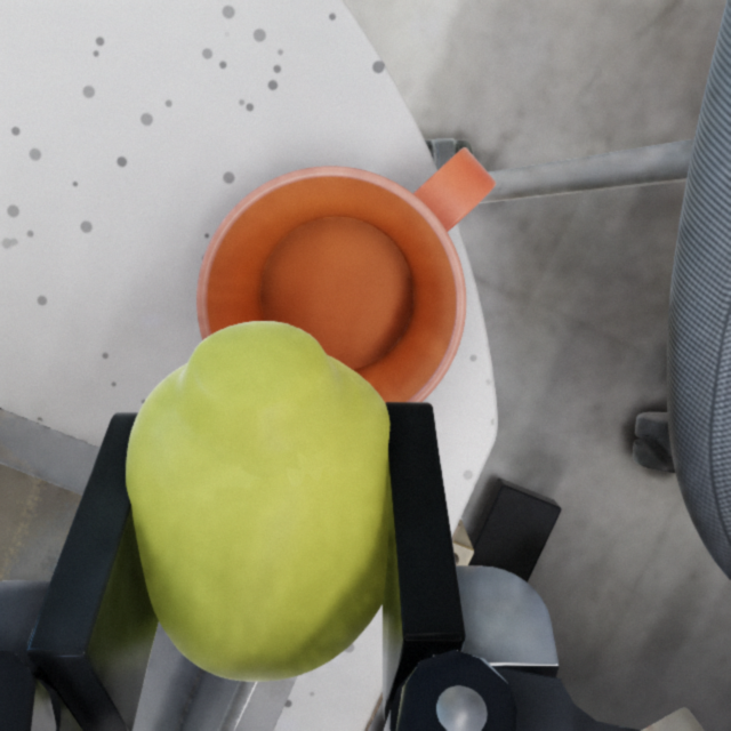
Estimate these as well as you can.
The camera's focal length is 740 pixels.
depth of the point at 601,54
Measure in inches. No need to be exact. 29 in.
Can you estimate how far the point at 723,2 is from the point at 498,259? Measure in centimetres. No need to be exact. 33 cm.
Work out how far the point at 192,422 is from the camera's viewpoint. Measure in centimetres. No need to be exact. 8 cm.
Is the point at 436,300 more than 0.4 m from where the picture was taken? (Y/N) N.
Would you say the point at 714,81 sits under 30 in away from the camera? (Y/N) Y.
